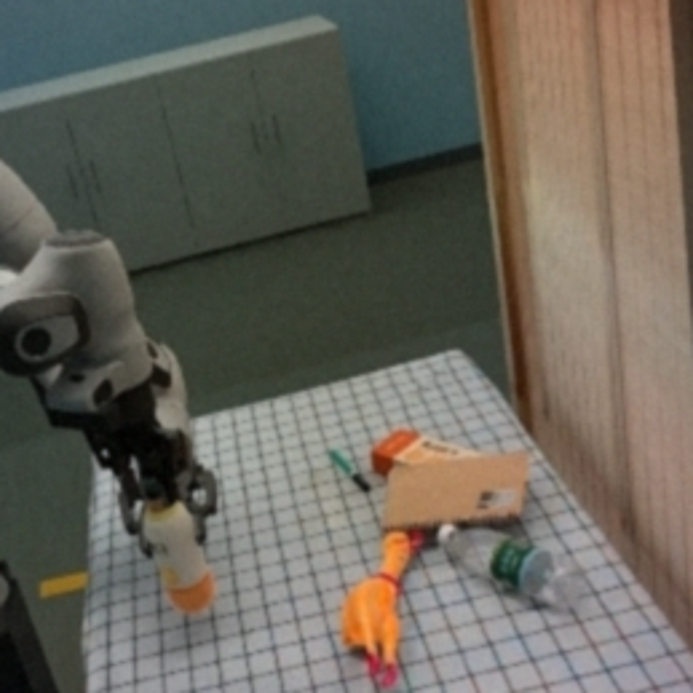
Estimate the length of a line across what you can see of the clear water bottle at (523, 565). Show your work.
Actual size ≈ 20.5 cm
Edge pixels: (449, 534), (582, 591)
Size in the image = √((582 - 449)² + (591 - 534)²) = 145 px
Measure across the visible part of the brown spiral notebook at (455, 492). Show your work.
Actual size ≈ 20.2 cm
Edge pixels: (385, 501), (524, 485)
Size in the image = √((524 - 385)² + (501 - 485)²) = 140 px
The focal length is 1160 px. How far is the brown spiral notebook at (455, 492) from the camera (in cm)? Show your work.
Distance = focal length · actual size / size in the image = 1160 · 20.2 / 140 = 167.4 cm
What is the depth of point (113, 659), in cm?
159.1
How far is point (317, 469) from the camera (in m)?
1.929
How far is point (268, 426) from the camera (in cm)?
209.8
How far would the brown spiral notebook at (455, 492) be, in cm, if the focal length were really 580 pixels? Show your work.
Distance = focal length · actual size / size in the image = 580 · 20.2 / 140 = 83.7 cm
